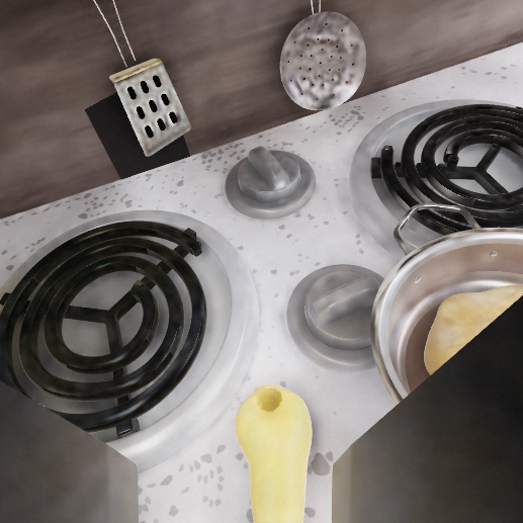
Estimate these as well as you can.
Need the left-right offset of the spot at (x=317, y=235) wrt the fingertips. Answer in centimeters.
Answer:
Around 3.6 centimeters to the right.
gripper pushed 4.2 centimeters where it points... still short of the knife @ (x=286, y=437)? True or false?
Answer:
true
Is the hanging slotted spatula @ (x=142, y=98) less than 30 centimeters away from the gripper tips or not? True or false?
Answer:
true
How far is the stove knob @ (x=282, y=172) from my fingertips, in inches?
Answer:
The gap is 7.1 inches.
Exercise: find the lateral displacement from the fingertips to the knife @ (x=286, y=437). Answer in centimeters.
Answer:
Looks like 1.4 centimeters to the right.
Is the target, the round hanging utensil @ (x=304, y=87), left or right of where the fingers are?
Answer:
The answer is right.
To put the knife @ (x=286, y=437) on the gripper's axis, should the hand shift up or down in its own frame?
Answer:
Go down.
